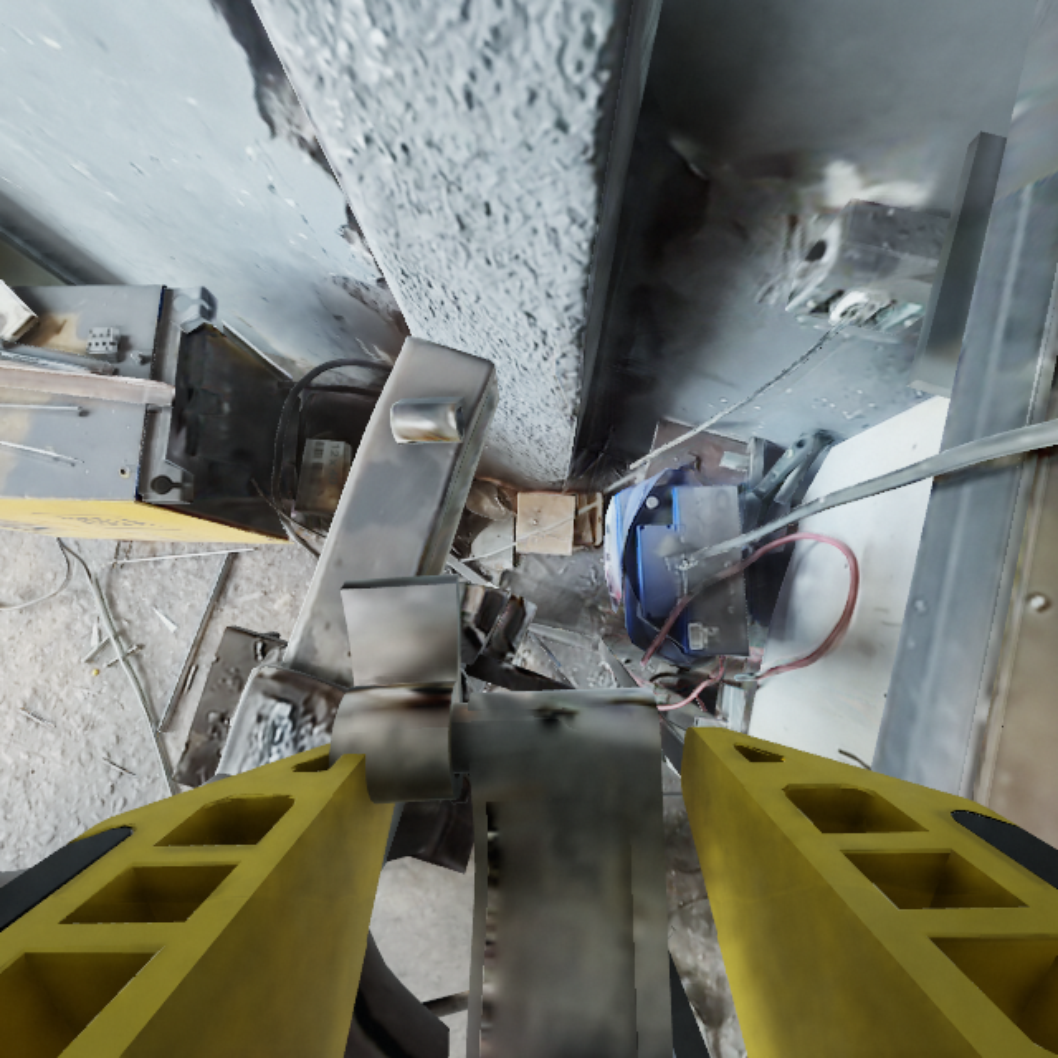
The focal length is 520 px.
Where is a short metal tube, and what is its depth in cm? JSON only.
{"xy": [448, 412], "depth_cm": 25.0}
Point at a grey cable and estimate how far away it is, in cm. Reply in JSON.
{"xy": [948, 460], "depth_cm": 15.7}
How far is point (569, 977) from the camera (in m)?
0.076
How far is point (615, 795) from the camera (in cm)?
8.0
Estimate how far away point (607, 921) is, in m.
0.077
